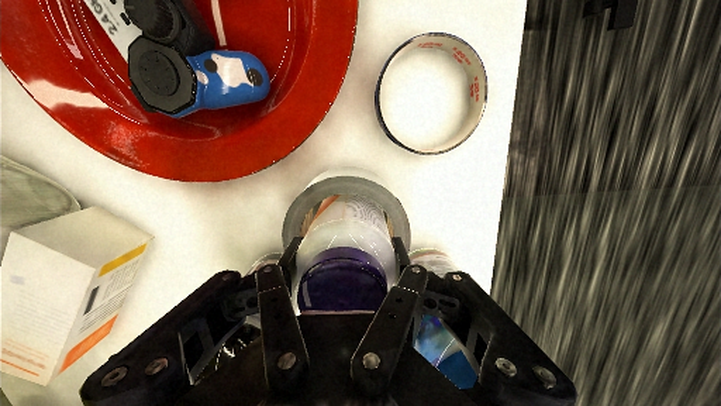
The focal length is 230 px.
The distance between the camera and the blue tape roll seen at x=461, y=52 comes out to 17.7 cm.
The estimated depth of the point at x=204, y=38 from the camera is 15.7 cm.
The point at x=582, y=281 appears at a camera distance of 112.4 cm.
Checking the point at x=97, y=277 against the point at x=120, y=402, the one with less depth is the point at x=120, y=402.
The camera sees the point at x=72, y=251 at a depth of 17.5 cm.
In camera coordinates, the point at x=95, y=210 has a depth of 21.1 cm.
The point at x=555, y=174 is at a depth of 96.8 cm.
